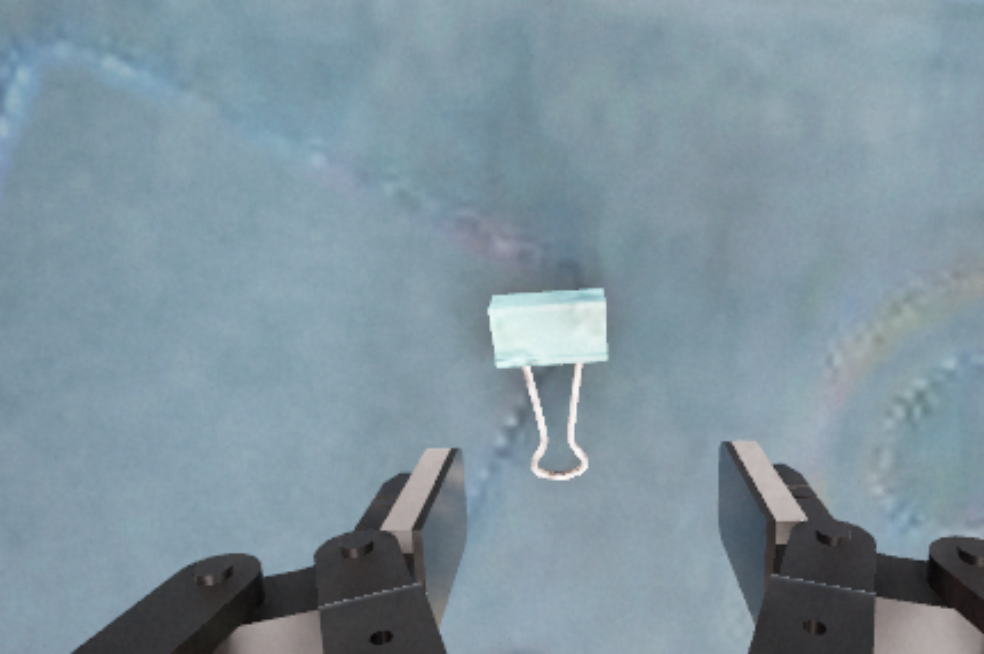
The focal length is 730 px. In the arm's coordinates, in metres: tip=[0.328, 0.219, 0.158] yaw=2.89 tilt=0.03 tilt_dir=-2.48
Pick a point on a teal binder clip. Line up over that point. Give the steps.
Teal binder clip: at (559, 321)
Spot straight below the gripper: (584, 402)
Offset right in the image ≈ -0.007 m
Offset up in the image ≈ 0.026 m
Image right, in the arm's axes = (cos(yaw), sin(yaw)) = (cos(2.89), sin(2.89)) = (-0.969, 0.249)
Image up, in the arm's axes = (-sin(yaw), cos(yaw)) = (-0.249, -0.969)
Move = offset right · image right + offset up · image up = -0.007 · (-0.969, 0.249) + 0.026 · (-0.249, -0.969) = (0.000, -0.027) m
New position = tip + move = (0.328, 0.219) + (0.000, -0.027) = (0.328, 0.192) m
Distance to move = √(0.000² + (-0.027)²) = 0.027 m
Lined up to begin with (within 0.02 m)? 0.027 ≥ 0.02, so no
